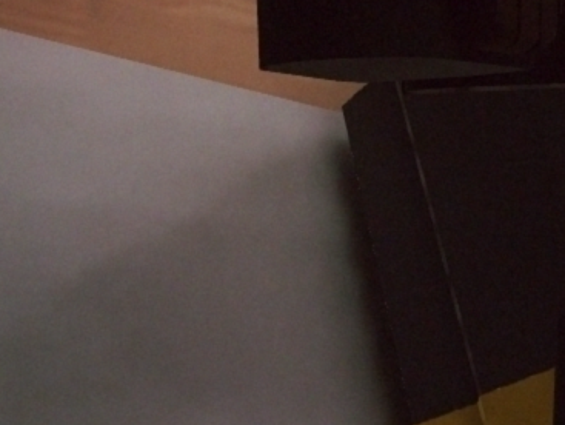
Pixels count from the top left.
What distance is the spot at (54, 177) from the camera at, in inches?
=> 10.5 inches
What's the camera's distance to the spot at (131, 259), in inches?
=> 10.6 inches
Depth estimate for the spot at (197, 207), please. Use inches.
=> 11.6 inches
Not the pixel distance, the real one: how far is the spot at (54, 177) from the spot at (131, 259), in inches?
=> 1.5 inches
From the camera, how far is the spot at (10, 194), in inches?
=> 10.0 inches
